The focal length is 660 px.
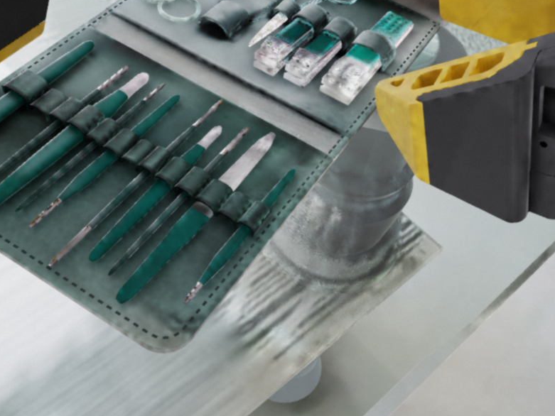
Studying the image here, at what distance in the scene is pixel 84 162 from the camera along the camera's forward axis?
25.5 cm

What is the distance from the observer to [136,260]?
0.231 metres

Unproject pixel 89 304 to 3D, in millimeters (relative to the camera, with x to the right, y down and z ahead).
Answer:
(-62, 32, 219)

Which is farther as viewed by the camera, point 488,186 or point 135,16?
point 135,16

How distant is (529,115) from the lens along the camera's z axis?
0.205 meters

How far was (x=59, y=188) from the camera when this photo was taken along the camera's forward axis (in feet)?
0.806

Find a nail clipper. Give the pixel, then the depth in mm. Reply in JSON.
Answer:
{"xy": [284, 44], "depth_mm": 295}

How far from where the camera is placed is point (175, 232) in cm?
23.8

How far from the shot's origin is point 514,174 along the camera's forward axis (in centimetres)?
21.9

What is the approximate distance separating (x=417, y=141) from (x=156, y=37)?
0.463 ft

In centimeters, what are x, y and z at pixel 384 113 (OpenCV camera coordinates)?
(4.1, -3.6, 25.3)

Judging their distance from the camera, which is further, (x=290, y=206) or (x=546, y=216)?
(x=290, y=206)

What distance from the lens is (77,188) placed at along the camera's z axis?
24.4cm

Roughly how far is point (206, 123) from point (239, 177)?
33mm

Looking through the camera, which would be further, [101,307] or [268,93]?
[268,93]

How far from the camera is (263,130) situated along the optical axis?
0.910 feet
